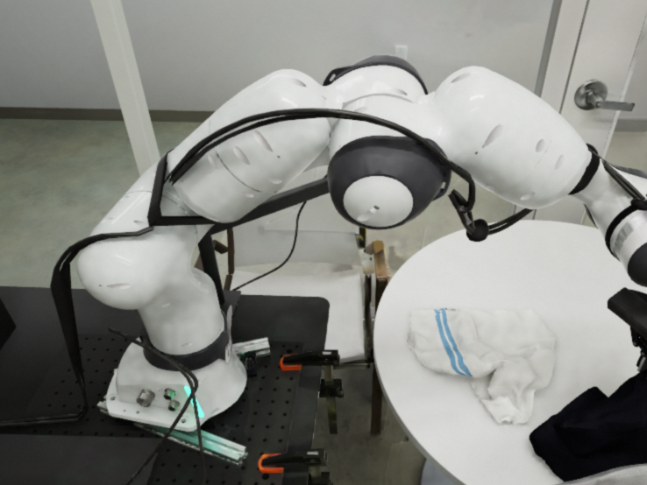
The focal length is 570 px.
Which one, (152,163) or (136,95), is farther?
(152,163)

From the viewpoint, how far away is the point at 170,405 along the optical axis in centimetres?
89.4

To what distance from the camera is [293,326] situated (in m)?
1.142

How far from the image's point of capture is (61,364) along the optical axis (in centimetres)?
107.6

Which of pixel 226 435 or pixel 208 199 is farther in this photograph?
pixel 226 435

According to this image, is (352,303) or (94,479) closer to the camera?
(94,479)

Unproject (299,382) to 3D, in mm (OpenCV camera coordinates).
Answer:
(-43, 255, 1031)

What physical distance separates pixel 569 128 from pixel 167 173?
0.471 metres

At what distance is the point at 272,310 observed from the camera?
117.9 centimetres

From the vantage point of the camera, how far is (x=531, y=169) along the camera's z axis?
57.0 centimetres

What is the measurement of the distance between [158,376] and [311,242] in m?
1.005

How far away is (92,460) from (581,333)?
0.999 metres

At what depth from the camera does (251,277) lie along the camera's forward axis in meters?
1.866

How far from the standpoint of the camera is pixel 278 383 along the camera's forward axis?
3.342ft

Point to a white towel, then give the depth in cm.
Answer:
[508,353], 118.7 cm

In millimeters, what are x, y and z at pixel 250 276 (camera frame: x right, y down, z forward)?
(-236, 111, 1871)

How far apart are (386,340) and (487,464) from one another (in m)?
0.345

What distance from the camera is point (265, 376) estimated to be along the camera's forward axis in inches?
40.65
